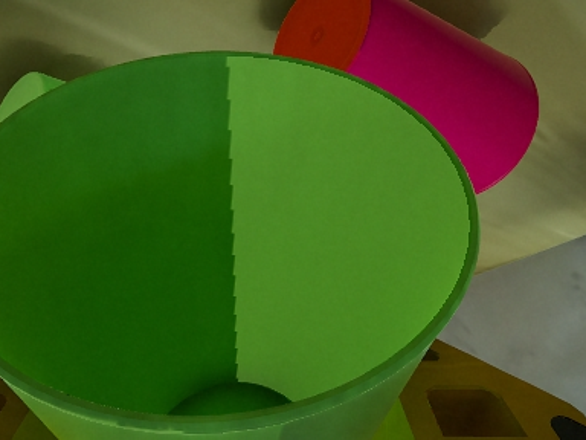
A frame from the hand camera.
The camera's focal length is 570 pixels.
### Please give distance of the green cup at pixel 55,269 from the surface at 327,87. Report lengths in cm. Number only.
5.0

### distance camera the surface at 360,9
Report lengths in cm. Number only.
16.3

### Are the camera and the surface at 17,122 less than 4 centimetres apart? (Y/N)
N

### Camera-to-green cup at pixel 55,269 range? Report lengths in cm. Number only.
8.6

